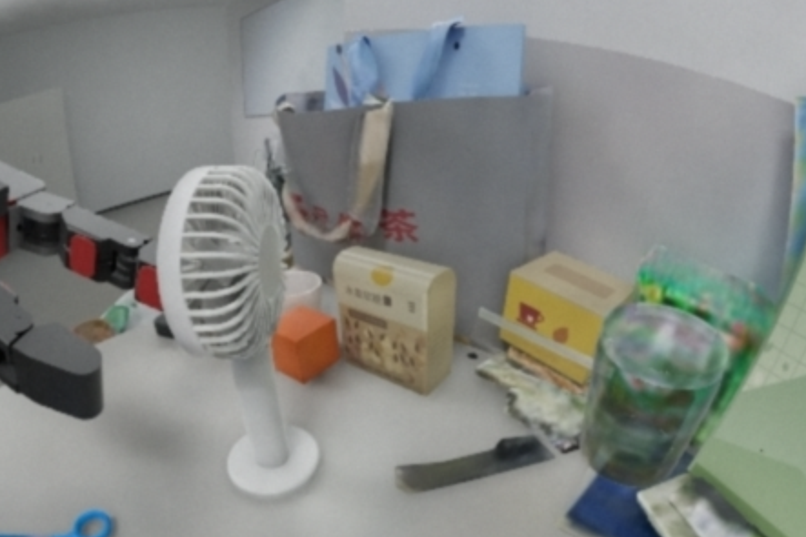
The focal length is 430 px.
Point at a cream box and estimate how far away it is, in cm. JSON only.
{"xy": [417, 350], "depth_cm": 35.5}
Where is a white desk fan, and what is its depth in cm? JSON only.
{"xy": [237, 293], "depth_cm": 21.0}
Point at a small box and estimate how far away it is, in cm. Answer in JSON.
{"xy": [574, 293], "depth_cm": 33.6}
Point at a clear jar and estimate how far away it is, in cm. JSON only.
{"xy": [663, 354], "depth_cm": 23.3}
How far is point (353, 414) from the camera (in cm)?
35.3
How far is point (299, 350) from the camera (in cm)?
36.9
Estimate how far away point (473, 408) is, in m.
0.360
